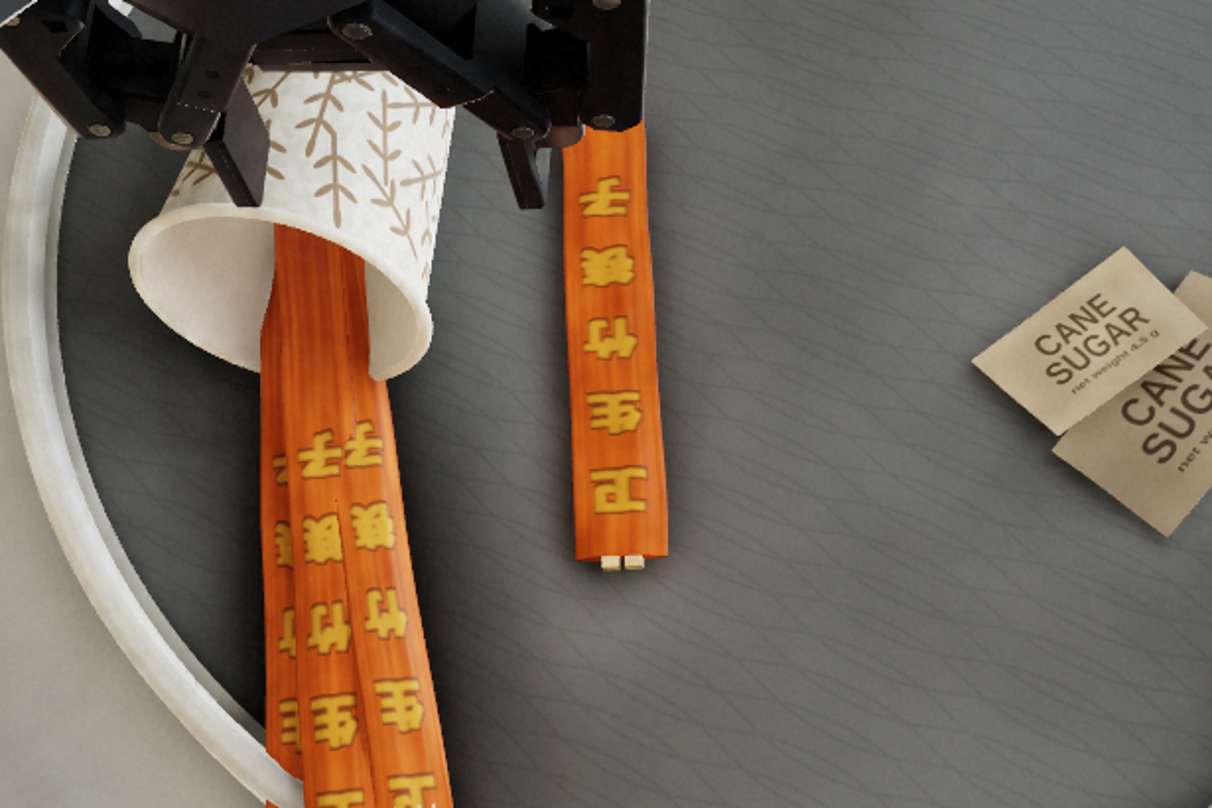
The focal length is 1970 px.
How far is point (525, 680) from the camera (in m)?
0.55
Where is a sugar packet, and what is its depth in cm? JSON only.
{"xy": [1041, 365], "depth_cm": 56.2}
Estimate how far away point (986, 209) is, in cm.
59.2
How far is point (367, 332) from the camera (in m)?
0.59
